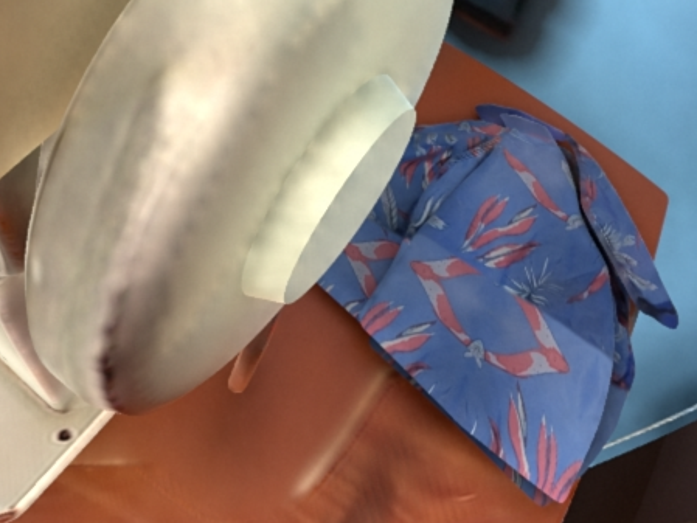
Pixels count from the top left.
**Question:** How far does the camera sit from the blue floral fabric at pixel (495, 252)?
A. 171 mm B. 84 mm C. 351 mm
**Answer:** C

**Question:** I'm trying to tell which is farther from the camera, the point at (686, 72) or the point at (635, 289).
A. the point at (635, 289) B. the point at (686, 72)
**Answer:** B

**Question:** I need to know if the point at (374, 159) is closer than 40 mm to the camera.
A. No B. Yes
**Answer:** A

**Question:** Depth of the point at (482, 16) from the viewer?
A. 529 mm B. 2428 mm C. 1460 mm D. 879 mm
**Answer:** A

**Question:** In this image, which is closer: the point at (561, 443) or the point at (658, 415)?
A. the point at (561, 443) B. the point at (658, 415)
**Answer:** A

